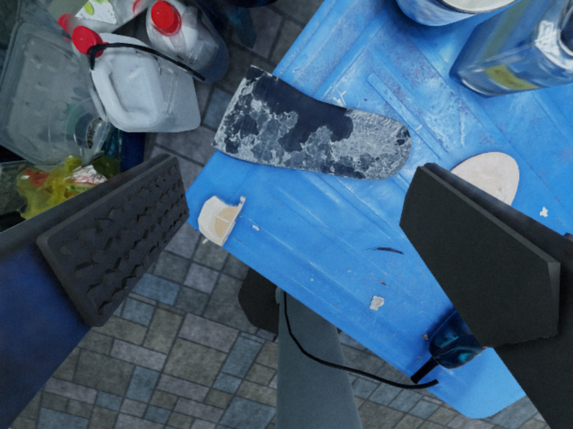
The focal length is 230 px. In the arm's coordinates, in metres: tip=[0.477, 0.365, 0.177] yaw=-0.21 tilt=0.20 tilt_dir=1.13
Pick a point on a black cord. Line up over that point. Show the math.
Black cord: at (341, 367)
Where the gripper would land: (288, 152)
Offset right in the image ≈ 0.098 m
Offset up in the image ≈ -0.340 m
Image right, in the arm's axes = (cos(yaw), sin(yaw)) = (cos(-0.21), sin(-0.21)) = (0.978, -0.208)
Image up, in the arm's axes = (-sin(yaw), cos(yaw)) = (0.208, 0.978)
Move = offset right · image right + offset up · image up = 0.098 · (0.978, -0.208) + (-0.340) · (0.208, 0.978) = (0.025, -0.353) m
Goal = tip + move = (0.477, 0.365) + (0.025, -0.353) = (0.502, 0.012) m
Distance to move = √(0.025² + (-0.353)²) = 0.354 m
Lined up to begin with (within 0.02 m)? 0.354 ≥ 0.02, so no
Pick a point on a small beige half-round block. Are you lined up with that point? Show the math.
Small beige half-round block: at (209, 220)
Where the gripper would land: (288, 152)
Offset right in the image ≈ -0.094 m
Offset up in the image ≈ -0.083 m
Image right, in the arm's axes = (cos(yaw), sin(yaw)) = (cos(-0.21), sin(-0.21)) = (0.978, -0.208)
Image up, in the arm's axes = (-sin(yaw), cos(yaw)) = (0.208, 0.978)
Move = offset right · image right + offset up · image up = -0.094 · (0.978, -0.208) + (-0.083) · (0.208, 0.978) = (-0.109, -0.062) m
Goal = tip + move = (0.477, 0.365) + (-0.109, -0.062) = (0.368, 0.303) m
Distance to move = √((-0.109)² + (-0.062)²) = 0.125 m
Lined up (within 0.02 m)? 0.125 ≥ 0.02, so no
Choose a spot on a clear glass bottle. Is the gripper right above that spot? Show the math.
Clear glass bottle: at (511, 61)
Where the gripper would land: (288, 152)
Offset right in the image ≈ 0.166 m
Offset up in the image ≈ 0.077 m
Image right, in the arm's axes = (cos(yaw), sin(yaw)) = (cos(-0.21), sin(-0.21)) = (0.978, -0.208)
Image up, in the arm's axes = (-sin(yaw), cos(yaw)) = (0.208, 0.978)
Move = offset right · image right + offset up · image up = 0.166 · (0.978, -0.208) + 0.077 · (0.208, 0.978) = (0.178, 0.041) m
Goal = tip + move = (0.477, 0.365) + (0.178, 0.041) = (0.655, 0.406) m
Distance to move = √(0.178² + 0.041²) = 0.183 m
Lined up (within 0.02 m)? 0.183 ≥ 0.02, so no
